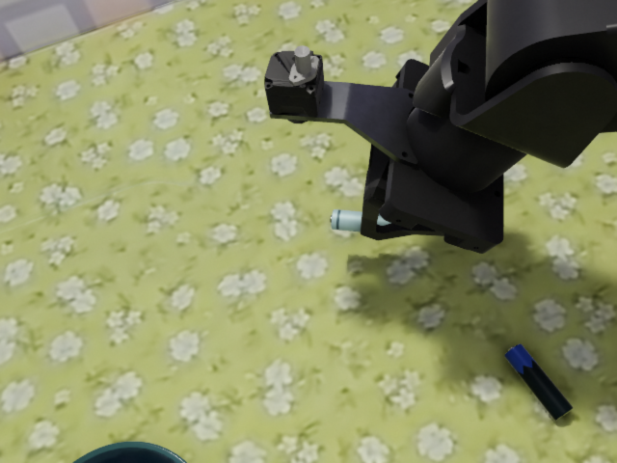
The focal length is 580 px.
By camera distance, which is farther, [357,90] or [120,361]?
[120,361]

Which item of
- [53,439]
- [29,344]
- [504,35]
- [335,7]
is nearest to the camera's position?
[504,35]

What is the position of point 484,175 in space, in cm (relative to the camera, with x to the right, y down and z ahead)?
(8.6, -2.8, 28.3)

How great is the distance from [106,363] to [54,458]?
0.07 meters

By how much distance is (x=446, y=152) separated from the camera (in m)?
0.28

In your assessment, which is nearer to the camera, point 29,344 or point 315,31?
point 29,344

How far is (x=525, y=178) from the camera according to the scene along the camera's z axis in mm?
455

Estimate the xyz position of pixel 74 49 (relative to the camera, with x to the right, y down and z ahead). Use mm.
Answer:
(-228, -177, 563)

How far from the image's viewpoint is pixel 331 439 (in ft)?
1.21

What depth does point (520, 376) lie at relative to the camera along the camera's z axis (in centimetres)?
38.0

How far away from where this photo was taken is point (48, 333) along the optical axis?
1.379 ft

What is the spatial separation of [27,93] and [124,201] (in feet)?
0.55

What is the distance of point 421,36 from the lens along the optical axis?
0.54 metres

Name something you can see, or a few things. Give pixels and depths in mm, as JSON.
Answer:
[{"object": "black battery", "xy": [553, 401], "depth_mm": 358}, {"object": "pale grey battery", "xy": [348, 217], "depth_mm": 388}]

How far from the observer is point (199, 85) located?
529mm

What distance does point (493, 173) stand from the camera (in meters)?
0.28

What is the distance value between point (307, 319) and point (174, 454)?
0.440 feet

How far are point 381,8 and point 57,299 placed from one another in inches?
15.65
